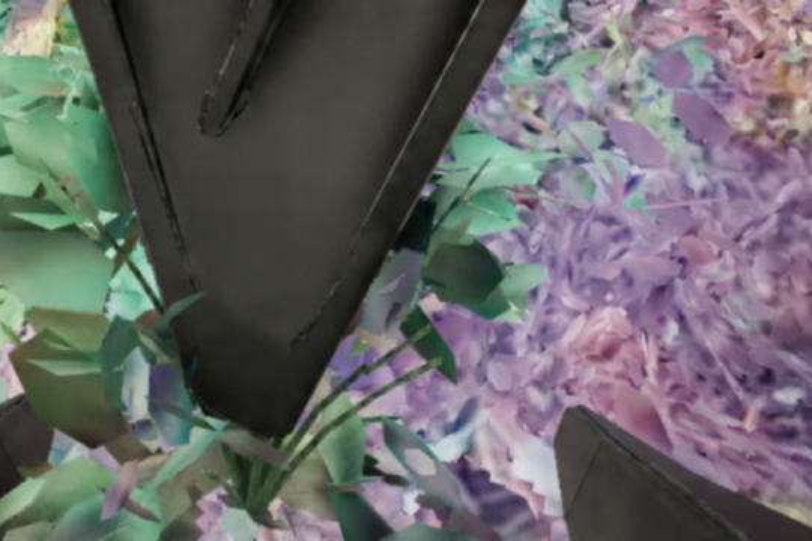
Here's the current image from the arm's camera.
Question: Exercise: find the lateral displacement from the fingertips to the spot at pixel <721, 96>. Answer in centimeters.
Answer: Right by 18.8 centimetres.

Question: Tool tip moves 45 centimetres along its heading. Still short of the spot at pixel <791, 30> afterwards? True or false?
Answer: False.

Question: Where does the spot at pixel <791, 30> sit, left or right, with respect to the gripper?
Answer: Right.

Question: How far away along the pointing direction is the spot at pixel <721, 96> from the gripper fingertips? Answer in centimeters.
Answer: About 27.5 centimetres.

